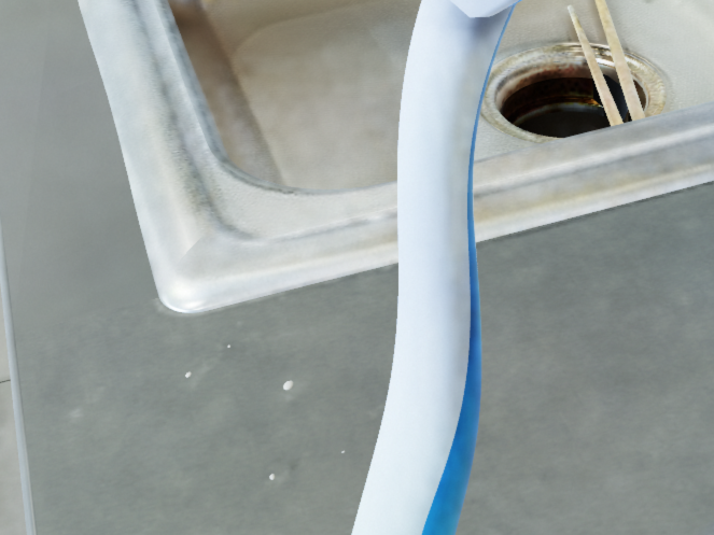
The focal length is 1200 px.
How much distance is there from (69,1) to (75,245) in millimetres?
194

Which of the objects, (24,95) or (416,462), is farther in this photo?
(24,95)

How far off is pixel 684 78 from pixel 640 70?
3.0 centimetres

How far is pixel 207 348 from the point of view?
14.49 inches

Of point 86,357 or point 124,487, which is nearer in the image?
point 124,487

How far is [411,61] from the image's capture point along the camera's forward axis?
0.14 m

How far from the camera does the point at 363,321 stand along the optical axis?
37.1 cm

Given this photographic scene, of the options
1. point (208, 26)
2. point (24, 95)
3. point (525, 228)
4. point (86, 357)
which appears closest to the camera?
point (86, 357)

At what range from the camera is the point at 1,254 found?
0.42 metres

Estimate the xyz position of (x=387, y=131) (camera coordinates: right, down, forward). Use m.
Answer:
(0.017, -0.078, 0.694)

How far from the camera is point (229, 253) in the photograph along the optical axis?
0.40 metres

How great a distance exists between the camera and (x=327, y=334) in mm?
368

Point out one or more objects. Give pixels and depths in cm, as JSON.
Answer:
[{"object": "chopstick", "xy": [628, 87], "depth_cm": 69.0}]

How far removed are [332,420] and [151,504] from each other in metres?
0.06

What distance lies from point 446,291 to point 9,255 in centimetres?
28.2

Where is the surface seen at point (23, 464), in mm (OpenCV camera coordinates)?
(-94, 56, 338)

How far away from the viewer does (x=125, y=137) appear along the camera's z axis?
1.526 feet

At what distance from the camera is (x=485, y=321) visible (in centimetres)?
36.6
